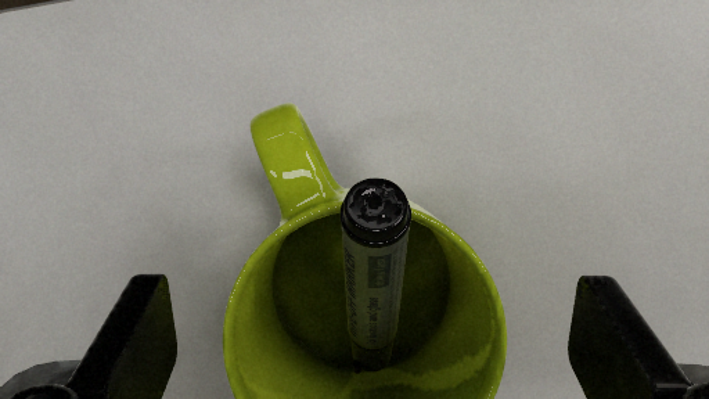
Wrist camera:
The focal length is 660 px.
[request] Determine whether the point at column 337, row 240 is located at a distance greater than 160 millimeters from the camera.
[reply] yes
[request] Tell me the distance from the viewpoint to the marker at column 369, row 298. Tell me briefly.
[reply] I'd estimate 201 millimeters.
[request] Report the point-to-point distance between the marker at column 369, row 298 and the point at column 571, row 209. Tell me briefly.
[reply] roughly 127 millimeters
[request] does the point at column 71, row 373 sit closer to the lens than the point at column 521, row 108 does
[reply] yes
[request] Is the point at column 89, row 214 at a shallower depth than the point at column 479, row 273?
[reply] no
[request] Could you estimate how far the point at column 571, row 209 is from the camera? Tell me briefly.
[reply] The depth is 286 millimeters.
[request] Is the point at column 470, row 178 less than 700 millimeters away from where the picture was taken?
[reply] yes
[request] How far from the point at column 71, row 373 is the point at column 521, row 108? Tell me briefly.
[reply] It comes to 221 millimeters.
